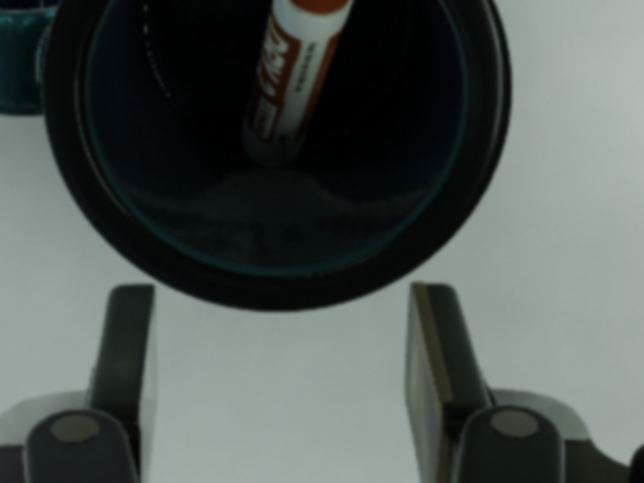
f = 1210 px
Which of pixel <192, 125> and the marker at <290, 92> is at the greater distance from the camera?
pixel <192, 125>
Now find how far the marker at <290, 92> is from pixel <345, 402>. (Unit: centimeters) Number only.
14.2
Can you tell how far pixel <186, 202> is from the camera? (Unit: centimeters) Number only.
30.3
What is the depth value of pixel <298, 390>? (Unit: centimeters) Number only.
40.1
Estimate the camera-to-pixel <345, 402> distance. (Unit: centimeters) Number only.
40.3
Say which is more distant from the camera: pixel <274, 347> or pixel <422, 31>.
pixel <274, 347>
